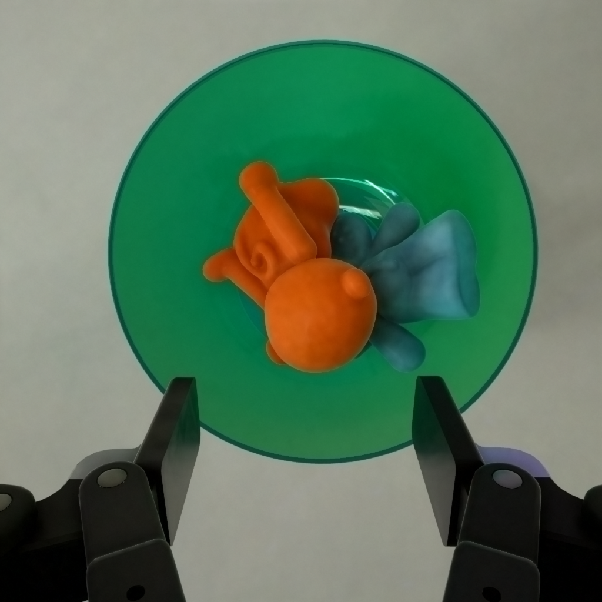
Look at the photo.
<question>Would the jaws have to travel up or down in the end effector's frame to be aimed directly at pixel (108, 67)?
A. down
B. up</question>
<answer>B</answer>
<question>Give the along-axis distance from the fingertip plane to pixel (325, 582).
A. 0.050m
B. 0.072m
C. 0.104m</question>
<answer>B</answer>
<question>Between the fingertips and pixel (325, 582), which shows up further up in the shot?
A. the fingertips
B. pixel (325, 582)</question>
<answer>A</answer>
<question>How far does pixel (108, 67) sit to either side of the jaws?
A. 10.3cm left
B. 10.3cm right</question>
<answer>A</answer>
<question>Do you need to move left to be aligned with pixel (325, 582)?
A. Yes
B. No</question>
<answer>B</answer>
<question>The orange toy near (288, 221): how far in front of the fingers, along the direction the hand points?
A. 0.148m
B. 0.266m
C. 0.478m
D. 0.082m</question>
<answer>D</answer>
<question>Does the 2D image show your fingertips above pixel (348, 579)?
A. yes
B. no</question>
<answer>A</answer>
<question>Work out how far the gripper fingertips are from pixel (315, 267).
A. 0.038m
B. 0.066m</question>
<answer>B</answer>
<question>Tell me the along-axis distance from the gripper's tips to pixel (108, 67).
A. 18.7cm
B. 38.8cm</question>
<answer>A</answer>
